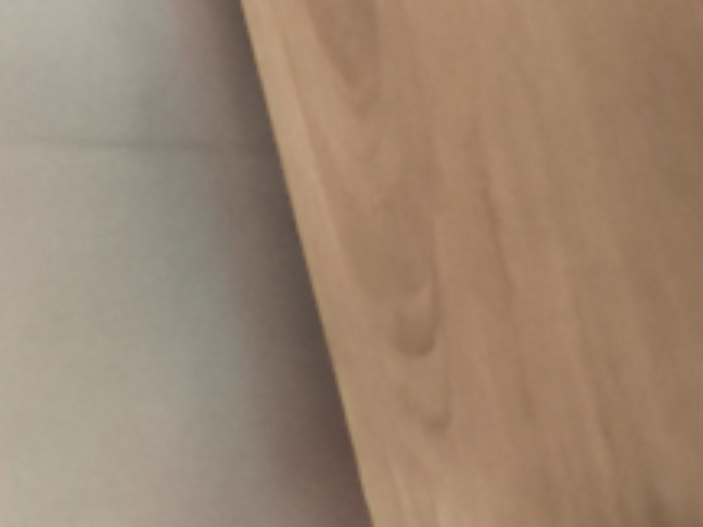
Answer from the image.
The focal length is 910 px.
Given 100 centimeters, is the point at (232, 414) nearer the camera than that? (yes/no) yes
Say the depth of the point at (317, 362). The depth at the point at (317, 362) is 62.0 centimeters.
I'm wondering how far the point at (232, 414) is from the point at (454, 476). The point at (232, 414) lies at a distance from the point at (454, 476) of about 16.5 centimeters.
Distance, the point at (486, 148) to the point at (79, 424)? The point at (486, 148) and the point at (79, 424) sit about 25.2 centimeters from each other.
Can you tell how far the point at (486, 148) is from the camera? The point at (486, 148) has a depth from the camera of 41.9 centimeters.
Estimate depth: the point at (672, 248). In this image, the depth of the point at (672, 248) is roughly 37.1 centimeters.
